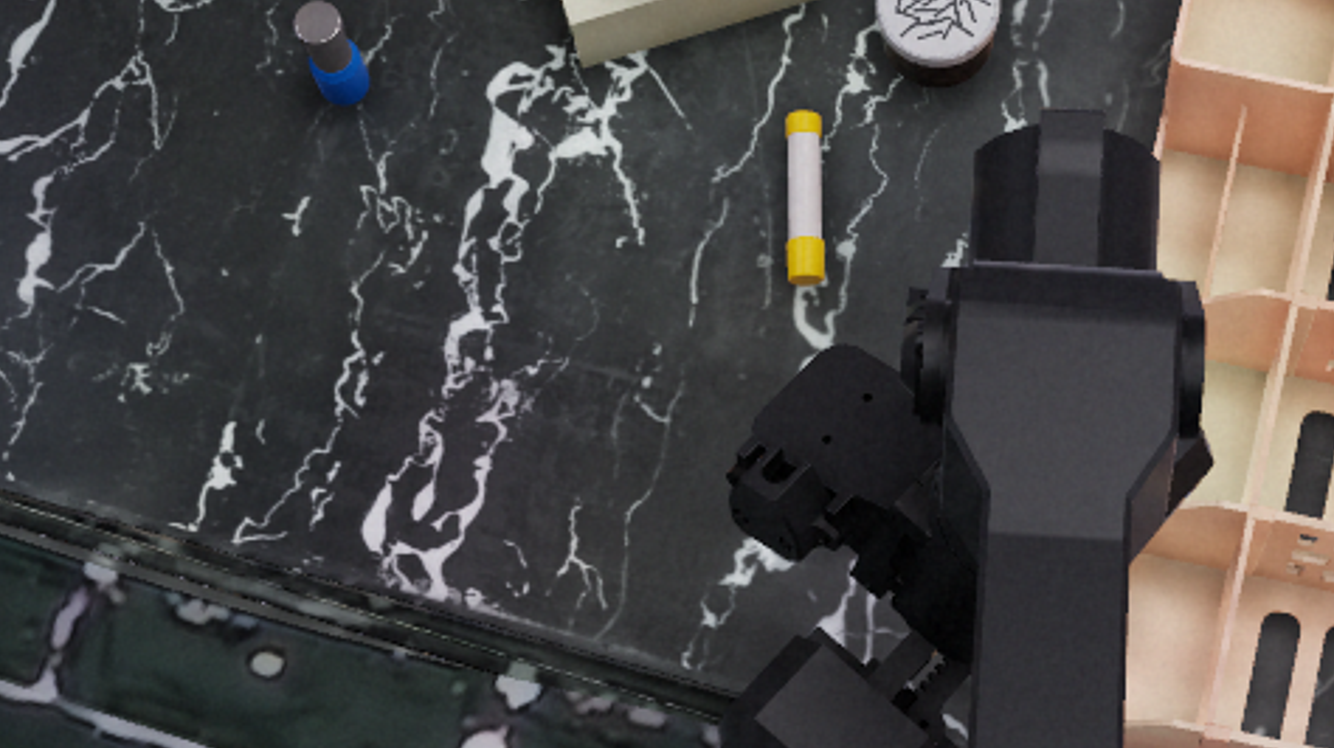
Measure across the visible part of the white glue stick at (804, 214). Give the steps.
Actual span ≈ 7.1 cm
Edge pixels: (803, 110), (806, 286)
Apparent span = √((806 - 803)² + (286 - 110)²) = 176 px
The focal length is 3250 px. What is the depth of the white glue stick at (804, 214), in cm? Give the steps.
Distance = focal length · actual span / apparent span = 3250 · 7.1 / 176 = 131.1 cm
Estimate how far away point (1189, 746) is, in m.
1.155
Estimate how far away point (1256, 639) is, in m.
1.222
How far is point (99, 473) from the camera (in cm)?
124.6
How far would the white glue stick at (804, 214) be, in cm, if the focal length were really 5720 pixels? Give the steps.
Distance = focal length · actual span / apparent span = 5720 · 7.1 / 176 = 230.8 cm
